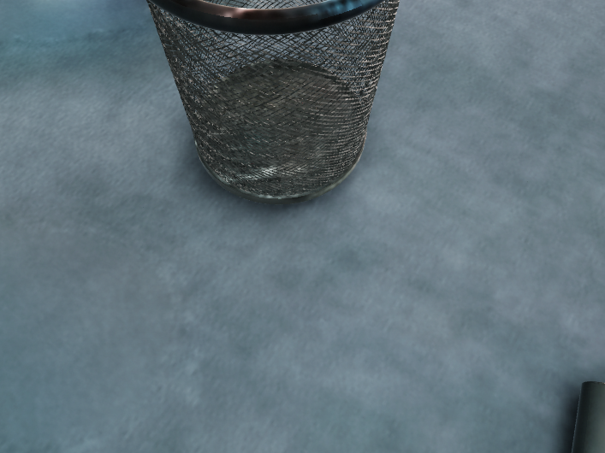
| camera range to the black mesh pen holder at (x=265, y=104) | 8 inches |
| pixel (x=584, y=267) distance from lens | 7 inches |
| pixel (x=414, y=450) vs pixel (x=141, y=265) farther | Pixel (x=141, y=265) |
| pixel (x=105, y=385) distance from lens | 6 inches |
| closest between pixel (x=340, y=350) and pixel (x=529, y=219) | Pixel (x=340, y=350) |
